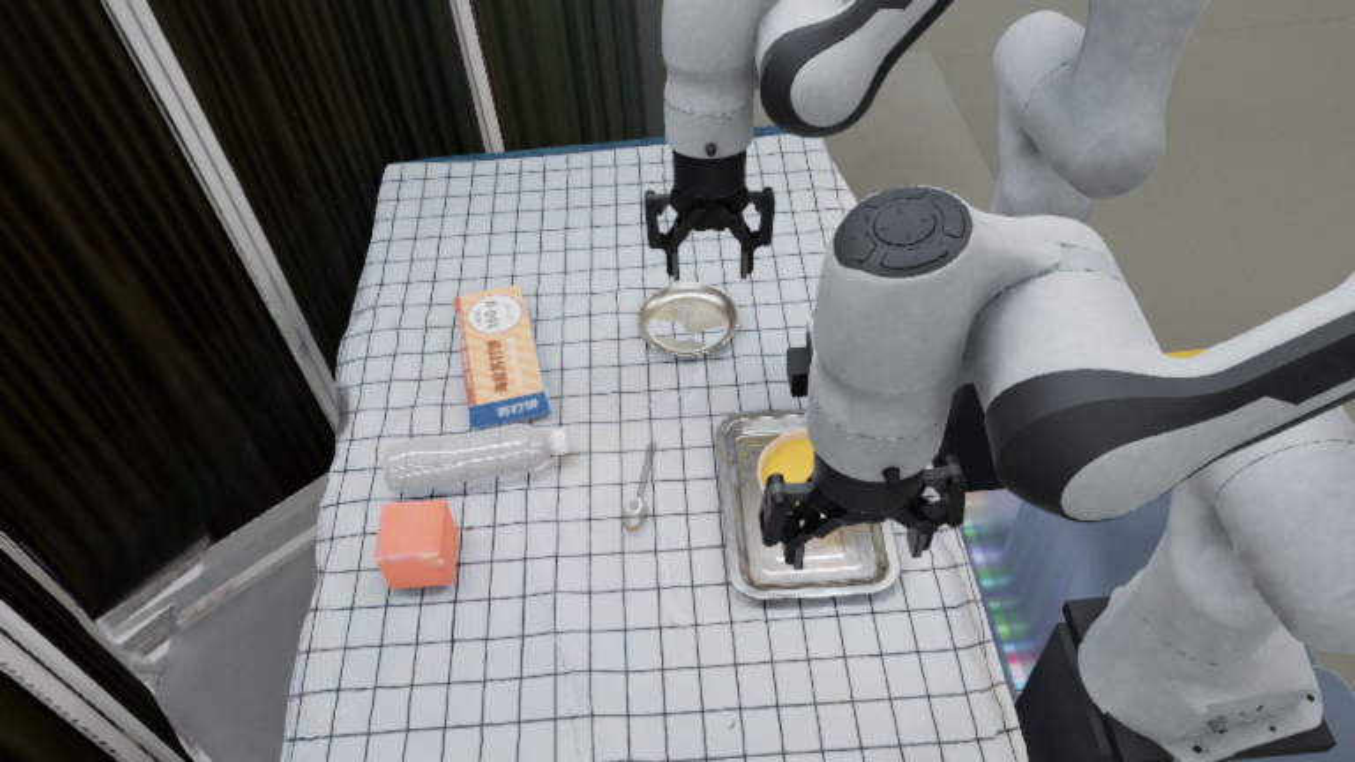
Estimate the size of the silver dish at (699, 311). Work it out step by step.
Real size ≈ 13.9 cm
Opposite edges: (637, 319), (739, 319)
Size in the image = 739 − 637 = 102 px
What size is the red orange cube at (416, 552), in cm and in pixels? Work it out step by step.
Real size ≈ 9.6 cm
Opposite edges: (413, 501), (419, 586)
Size in the image = √((419 − 413)² + (586 − 501)²) = 85 px
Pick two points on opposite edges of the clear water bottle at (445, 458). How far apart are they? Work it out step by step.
Real size ≈ 19.5 cm
Opposite edges: (383, 469), (550, 441)
Size in the image = √((550 − 383)² + (469 − 441)²) = 169 px
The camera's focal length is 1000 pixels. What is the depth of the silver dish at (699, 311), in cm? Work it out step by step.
Depth = focal length × real size / size in the image = 1000 × 13.9 / 102 = 136.3 cm
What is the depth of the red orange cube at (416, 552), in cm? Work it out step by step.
Depth = focal length × real size / size in the image = 1000 × 9.6 / 85 = 112.9 cm
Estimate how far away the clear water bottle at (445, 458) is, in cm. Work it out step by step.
Depth = focal length × real size / size in the image = 1000 × 19.5 / 169 = 115.4 cm
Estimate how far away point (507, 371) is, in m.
1.262
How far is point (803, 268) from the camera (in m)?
1.427
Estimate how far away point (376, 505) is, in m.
1.190
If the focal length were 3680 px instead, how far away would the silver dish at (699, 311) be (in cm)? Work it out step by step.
Depth = focal length × real size / size in the image = 3680 × 13.9 / 102 = 501.5 cm
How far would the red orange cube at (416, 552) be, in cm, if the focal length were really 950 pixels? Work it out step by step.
Depth = focal length × real size / size in the image = 950 × 9.6 / 85 = 107.3 cm
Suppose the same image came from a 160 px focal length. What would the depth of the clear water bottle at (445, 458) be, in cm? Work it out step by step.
Depth = focal length × real size / size in the image = 160 × 19.5 / 169 = 18.5 cm
